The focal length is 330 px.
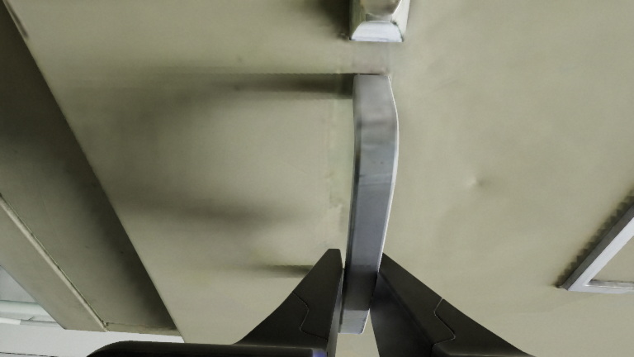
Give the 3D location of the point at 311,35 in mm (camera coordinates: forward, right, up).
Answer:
(83, -1, 36)

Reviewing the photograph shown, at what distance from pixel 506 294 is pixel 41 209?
23.6cm

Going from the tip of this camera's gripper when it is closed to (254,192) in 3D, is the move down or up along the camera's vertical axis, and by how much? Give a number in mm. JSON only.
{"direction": "up", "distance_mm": 24}

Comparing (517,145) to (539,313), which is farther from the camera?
(539,313)

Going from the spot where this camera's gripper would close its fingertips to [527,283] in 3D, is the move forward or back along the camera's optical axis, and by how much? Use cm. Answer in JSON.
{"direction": "forward", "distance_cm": 2.9}

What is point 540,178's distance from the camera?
10.6 cm

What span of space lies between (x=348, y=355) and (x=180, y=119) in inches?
6.70

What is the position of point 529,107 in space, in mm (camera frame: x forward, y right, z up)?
(91, 58, 19)

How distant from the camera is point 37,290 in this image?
0.23m

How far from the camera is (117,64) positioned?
3.59 inches

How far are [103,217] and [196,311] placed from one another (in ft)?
0.23

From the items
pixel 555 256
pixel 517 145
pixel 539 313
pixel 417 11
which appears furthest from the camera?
pixel 539 313

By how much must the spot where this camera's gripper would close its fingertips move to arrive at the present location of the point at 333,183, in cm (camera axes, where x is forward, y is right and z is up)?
(0.0, -0.6, 2.7)

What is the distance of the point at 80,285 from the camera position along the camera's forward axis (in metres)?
0.23

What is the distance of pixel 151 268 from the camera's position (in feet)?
0.51

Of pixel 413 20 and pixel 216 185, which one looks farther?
pixel 216 185

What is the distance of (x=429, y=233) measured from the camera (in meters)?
0.13

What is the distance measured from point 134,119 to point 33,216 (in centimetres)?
13.4

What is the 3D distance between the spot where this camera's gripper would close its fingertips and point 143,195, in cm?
7.9

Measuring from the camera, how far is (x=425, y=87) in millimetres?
89

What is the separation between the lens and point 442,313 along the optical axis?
71 mm

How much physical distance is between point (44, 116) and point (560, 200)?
0.20 m

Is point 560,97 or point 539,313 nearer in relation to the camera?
point 560,97

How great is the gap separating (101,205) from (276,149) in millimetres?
122

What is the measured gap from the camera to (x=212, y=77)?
0.301 feet

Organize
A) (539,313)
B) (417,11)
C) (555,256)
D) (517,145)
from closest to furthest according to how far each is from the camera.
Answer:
(417,11) → (517,145) → (555,256) → (539,313)

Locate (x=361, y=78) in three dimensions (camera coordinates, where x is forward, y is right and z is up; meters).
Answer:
(0.085, 0.011, 0.025)
